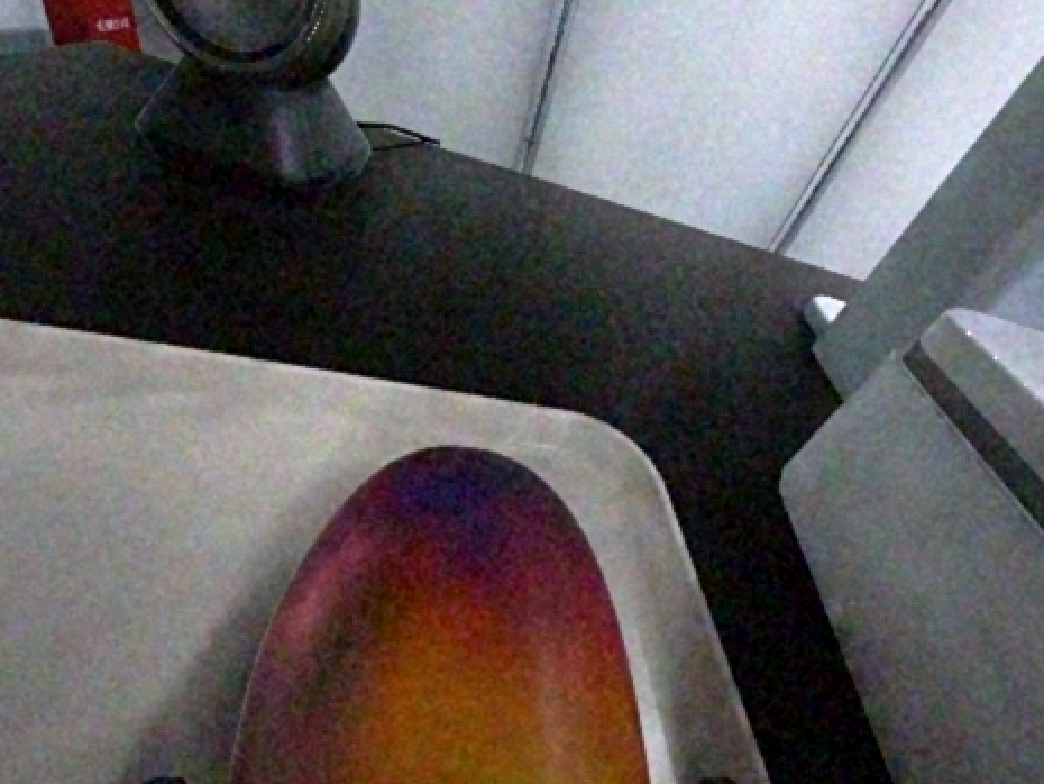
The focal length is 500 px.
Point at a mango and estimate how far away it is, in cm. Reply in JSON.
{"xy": [510, 767], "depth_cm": 6.0}
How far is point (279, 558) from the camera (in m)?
0.130
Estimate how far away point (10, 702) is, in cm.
9.7
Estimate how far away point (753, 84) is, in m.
1.569
